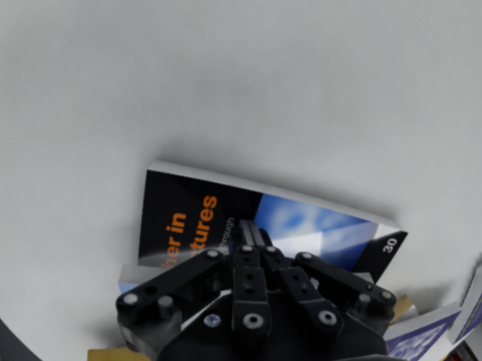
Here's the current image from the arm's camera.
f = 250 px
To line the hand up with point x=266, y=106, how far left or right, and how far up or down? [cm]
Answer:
Right: 1.4 cm, then up: 8.6 cm
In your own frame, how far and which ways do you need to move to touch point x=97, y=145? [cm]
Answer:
Left: 10.7 cm, then up: 6.2 cm, then forward: 1.9 cm
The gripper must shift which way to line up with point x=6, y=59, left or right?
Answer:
Left
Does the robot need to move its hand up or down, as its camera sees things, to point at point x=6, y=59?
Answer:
Up
